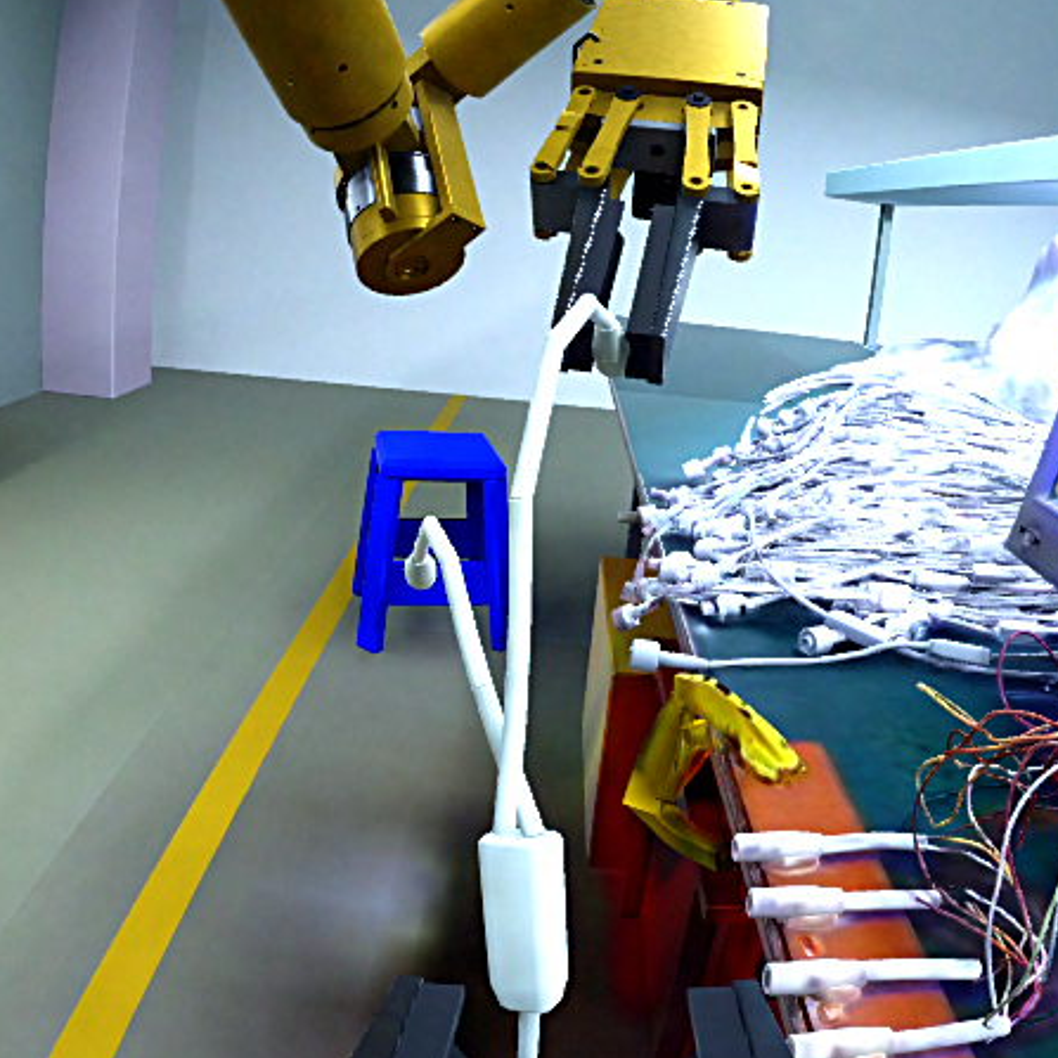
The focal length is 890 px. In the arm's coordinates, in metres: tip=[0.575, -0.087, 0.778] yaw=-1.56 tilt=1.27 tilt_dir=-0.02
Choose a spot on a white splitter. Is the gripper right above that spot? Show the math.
White splitter: at (517, 955)
Going straight down, the gripper lands: below the picture
Gap right in the picture ≈ -0.012 m
Gap up in the picture ≈ 0.027 m
Picture right, in the arm's axes = (cos(yaw), sin(yaw)) = (cos(-1.56), sin(-1.56)) = (0.011, -1.000)
Picture up, in the arm's axes = (-sin(yaw), cos(yaw)) = (1.000, 0.011)
Move = gap right * picture right + gap up * picture up = -0.012 * (0.011, -1.000) + 0.027 * (1.000, 0.011) = (0.027, 0.012) m
New position = tip + move = (0.575, -0.087) + (0.027, 0.012) = (0.602, -0.075) m
Length of the move = sqrt(0.027^2 + 0.012^2) = 0.030 m
Lined up (within 0.02 m)? 0.030 >= 0.02, so no
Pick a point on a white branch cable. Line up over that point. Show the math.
White branch cable: at (514, 734)
Going straight down, the gripper lands: below the picture
Gap right in the picture ≈ -0.016 m
Gap up in the picture ≈ 0.051 m
Picture right, in the arm's axes = (cos(yaw), sin(yaw)) = (cos(-1.56), sin(-1.56)) = (0.011, -1.000)
Picture up, in the arm's axes = (-sin(yaw), cos(yaw)) = (1.000, 0.011)
Move = gap right * picture right + gap up * picture up = -0.016 * (0.011, -1.000) + 0.051 * (1.000, 0.011) = (0.051, 0.017) m
New position = tip + move = (0.575, -0.087) + (0.051, 0.017) = (0.626, -0.070) m
Length of the move = sqrt(0.051^2 + 0.017^2) = 0.054 m
Lined up already (within 0.02 m)? 0.054 >= 0.02, so no
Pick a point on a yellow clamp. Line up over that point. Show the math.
Yellow clamp: at (647, 794)
Going straight down, the gripper lands: below the picture
Gap right in the picture ≈ 0.046 m
Gap up in the picture ≈ 0.298 m
Picture right, in the arm's axes = (cos(yaw), sin(yaw)) = (cos(-1.56), sin(-1.56)) = (0.011, -1.000)
Picture up, in the arm's axes = (-sin(yaw), cos(yaw)) = (1.000, 0.011)
Move = gap right * picture right + gap up * picture up = 0.046 * (0.011, -1.000) + 0.298 * (1.000, 0.011) = (0.299, -0.043) m
New position = tip + move = (0.575, -0.087) + (0.299, -0.043) = (0.874, -0.130) m
Length of the move = sqrt(0.299^2 + (-0.043)^2) = 0.302 m
Lined up already (within 0.02 m)? 0.302 >= 0.02, so no
